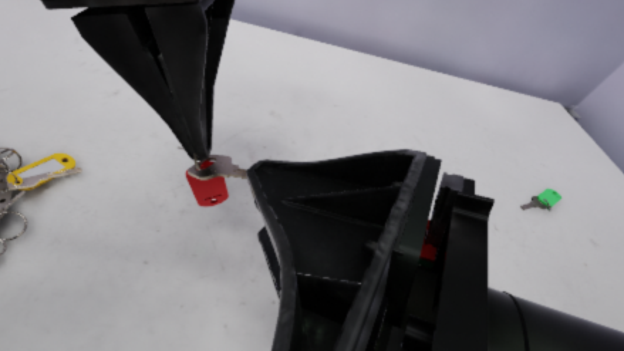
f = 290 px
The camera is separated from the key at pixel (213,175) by 15.9 cm.
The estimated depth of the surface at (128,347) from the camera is 19.6 cm.
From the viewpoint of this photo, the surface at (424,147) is 42.2 cm away.
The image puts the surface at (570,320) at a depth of 7.5 cm.
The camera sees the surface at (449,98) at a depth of 54.1 cm.
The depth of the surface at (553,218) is 38.2 cm.
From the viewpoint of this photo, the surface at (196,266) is 24.1 cm away.
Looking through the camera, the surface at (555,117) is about 59.1 cm away.
